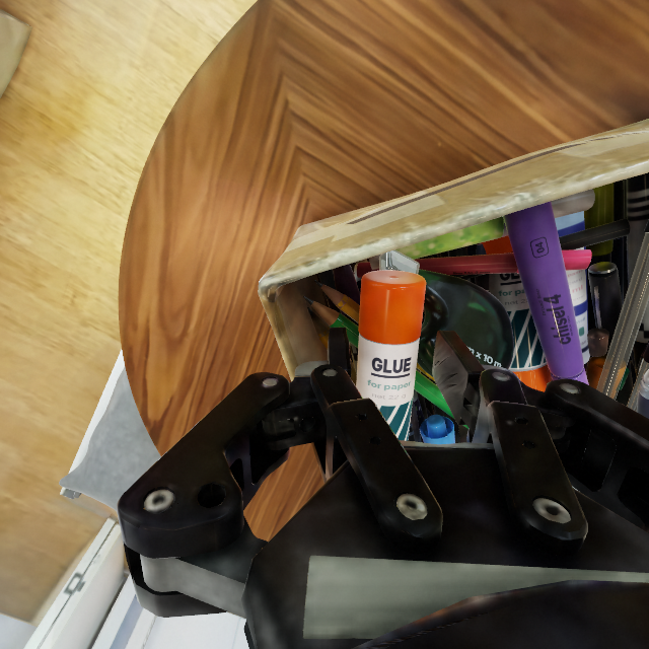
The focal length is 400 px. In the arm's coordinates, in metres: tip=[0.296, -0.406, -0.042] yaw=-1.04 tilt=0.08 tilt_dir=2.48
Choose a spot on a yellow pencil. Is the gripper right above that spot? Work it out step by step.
Yellow pencil: at (348, 304)
Spot straight below the gripper: (384, 328)
Gap right in the image ≈ -0.018 m
Gap up in the image ≈ 0.011 m
Image right, in the arm's axes = (cos(yaw), sin(yaw)) = (cos(-1.04), sin(-1.04)) = (0.506, -0.862)
Image up, in the arm's axes = (-sin(yaw), cos(yaw)) = (0.862, 0.506)
Move = gap right × image right + gap up × image up = -0.018 × (0.506, -0.862) + 0.011 × (0.862, 0.506) = (0.000, 0.021) m
Goal = tip + move = (0.296, -0.406) + (0.000, 0.021) = (0.296, -0.385) m
Length of the move = √(0.000² + 0.021²) = 0.021 m
Lined up (within 0.02 m)? 0.021 ≥ 0.02, so no
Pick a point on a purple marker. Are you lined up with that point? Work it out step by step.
Purple marker: at (532, 231)
Spot straight below the gripper: (384, 328)
Gap right in the image ≈ 0.055 m
Gap up in the image ≈ 0.049 m
Image right, in the arm's axes = (cos(yaw), sin(yaw)) = (cos(-1.04), sin(-1.04)) = (0.506, -0.862)
Image up, in the arm's axes = (-sin(yaw), cos(yaw)) = (0.862, 0.506)
Move = gap right × image right + gap up × image up = 0.055 × (0.506, -0.862) + 0.049 × (0.862, 0.506) = (0.070, -0.023) m
Goal = tip + move = (0.296, -0.406) + (0.070, -0.023) = (0.366, -0.429) m
Length of the move = √(0.070² + (-0.023)²) = 0.074 m
Lined up (within 0.02 m)? 0.074 ≥ 0.02, so no
